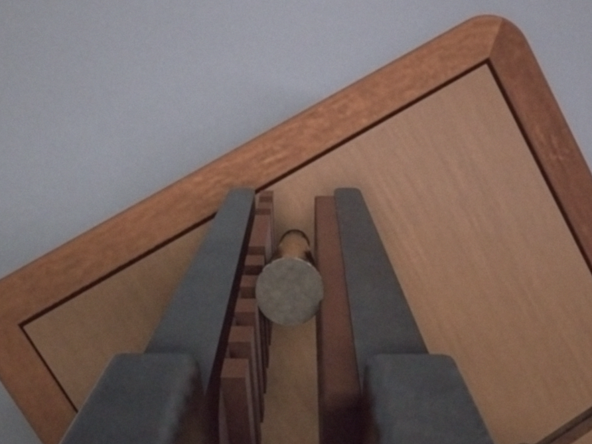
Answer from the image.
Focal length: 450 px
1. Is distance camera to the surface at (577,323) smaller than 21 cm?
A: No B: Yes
B
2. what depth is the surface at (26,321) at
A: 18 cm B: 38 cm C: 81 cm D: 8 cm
D
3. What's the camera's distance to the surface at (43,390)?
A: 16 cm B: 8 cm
B
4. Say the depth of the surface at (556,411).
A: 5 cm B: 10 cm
B
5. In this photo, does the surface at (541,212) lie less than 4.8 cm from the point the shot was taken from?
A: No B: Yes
A
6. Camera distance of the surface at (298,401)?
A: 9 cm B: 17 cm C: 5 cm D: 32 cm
A
